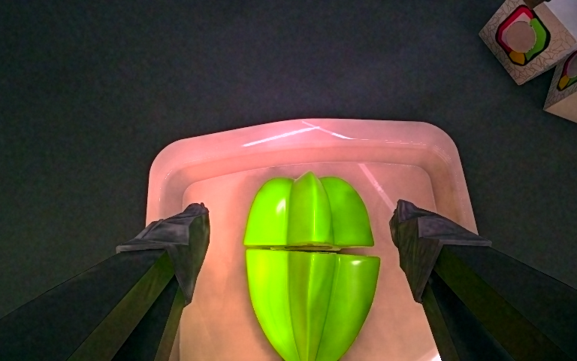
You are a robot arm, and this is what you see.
**Question:** Tell me the width of the green starfruit at (322, 212) in the real world. Report lengths in cm.
**Answer:** Roughly 3.0cm

**Question:** How much does the green starfruit at (322, 212) measure along its longest side? Report lengths in cm.
**Answer:** Roughly 4.7cm

**Question:** Give me the depth of the green starfruit at (322, 212). Report lengths in cm.
**Answer:** Roughly 11.5cm

